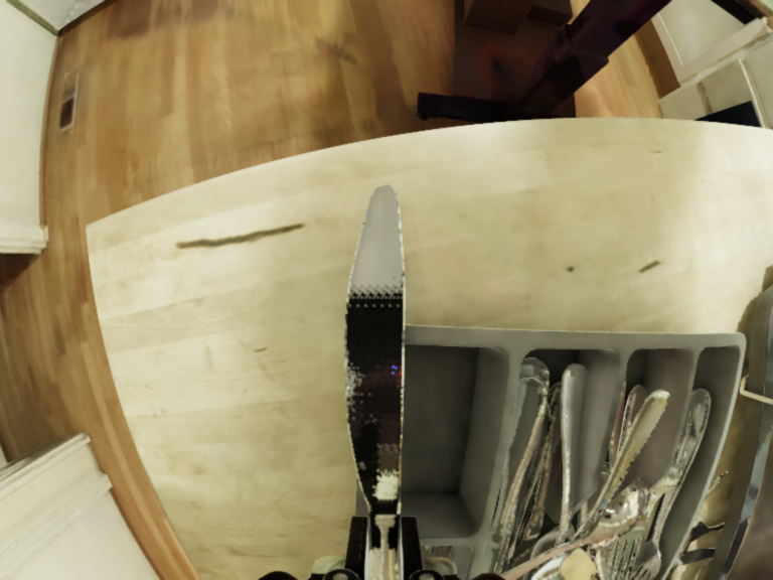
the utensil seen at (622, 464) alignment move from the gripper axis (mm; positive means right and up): [+130, +11]
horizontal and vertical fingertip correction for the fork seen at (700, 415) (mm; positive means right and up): [+226, +16]
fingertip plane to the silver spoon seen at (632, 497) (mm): 30
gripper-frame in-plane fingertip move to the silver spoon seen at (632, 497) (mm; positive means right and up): [+154, -23]
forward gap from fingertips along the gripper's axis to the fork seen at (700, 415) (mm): 49
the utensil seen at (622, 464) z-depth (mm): 156
